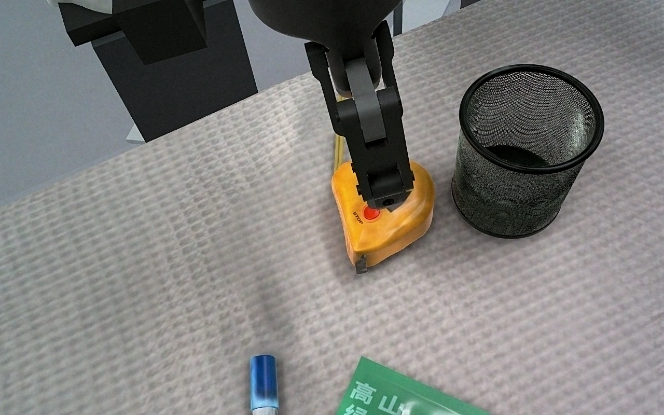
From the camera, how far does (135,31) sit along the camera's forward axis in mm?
218

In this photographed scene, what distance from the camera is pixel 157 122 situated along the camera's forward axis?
0.682 m

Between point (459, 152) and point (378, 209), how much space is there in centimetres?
10.2

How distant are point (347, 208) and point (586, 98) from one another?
16.6cm

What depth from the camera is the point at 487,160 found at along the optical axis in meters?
0.361

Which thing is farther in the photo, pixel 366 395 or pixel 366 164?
pixel 366 395

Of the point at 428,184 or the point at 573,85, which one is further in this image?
the point at 428,184

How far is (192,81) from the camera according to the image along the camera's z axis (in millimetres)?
657

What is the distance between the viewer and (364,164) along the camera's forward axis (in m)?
0.265

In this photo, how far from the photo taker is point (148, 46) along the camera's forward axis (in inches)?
8.84

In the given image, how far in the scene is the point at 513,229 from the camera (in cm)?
42.0

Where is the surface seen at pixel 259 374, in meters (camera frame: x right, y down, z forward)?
(-0.045, 0.103, 0.380)

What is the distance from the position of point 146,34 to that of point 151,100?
1.493 ft

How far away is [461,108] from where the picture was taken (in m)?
0.379

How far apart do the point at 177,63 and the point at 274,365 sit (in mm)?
368

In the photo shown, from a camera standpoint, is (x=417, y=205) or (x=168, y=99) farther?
(x=168, y=99)

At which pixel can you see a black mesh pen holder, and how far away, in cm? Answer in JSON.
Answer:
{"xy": [531, 203], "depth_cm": 38.8}

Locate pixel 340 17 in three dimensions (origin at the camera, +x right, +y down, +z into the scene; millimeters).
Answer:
(3, -74, 239)
